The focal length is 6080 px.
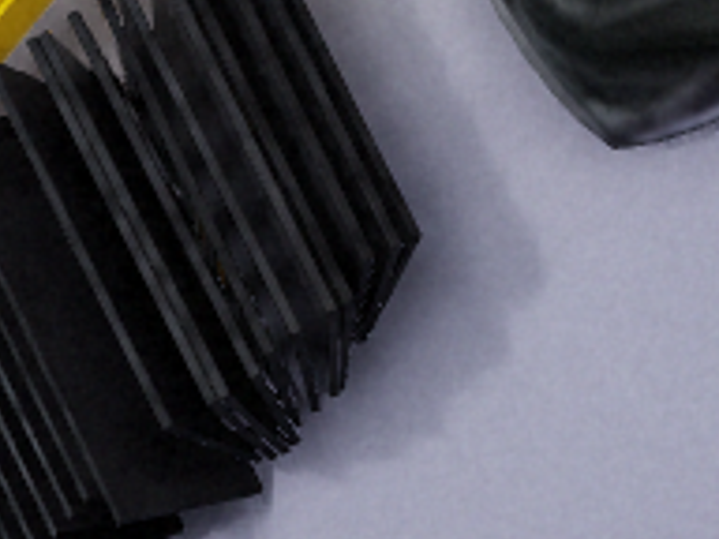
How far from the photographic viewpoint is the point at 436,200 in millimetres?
1144

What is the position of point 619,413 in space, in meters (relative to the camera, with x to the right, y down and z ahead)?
(0.048, 0.026, 1.112)

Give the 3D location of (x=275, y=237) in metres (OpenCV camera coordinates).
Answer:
(-0.016, -0.006, 1.132)

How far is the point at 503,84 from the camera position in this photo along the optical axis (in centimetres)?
114.8

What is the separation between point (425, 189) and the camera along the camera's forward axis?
1.146 metres

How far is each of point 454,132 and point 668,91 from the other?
1.83 inches

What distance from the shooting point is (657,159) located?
1.129 meters

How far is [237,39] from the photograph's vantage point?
3.776 ft

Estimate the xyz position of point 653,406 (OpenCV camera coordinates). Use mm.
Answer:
(54, 25, 1110)

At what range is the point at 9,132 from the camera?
1176mm

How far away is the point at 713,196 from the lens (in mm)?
1122

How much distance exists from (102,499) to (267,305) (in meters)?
0.047

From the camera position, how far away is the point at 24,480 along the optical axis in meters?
1.133

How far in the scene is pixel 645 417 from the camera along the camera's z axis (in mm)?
1110
